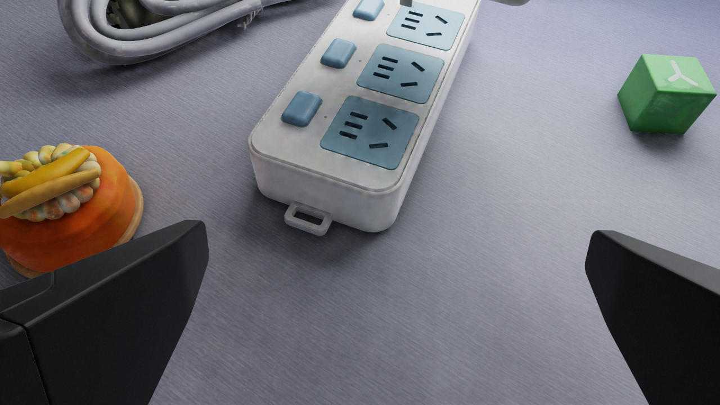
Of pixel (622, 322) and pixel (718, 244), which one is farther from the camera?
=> pixel (718, 244)
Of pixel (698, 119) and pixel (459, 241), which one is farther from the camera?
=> pixel (698, 119)
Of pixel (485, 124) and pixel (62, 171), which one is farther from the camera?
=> pixel (485, 124)
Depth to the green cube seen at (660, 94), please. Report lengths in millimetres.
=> about 236 millimeters
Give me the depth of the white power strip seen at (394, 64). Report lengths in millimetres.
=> about 235 millimeters
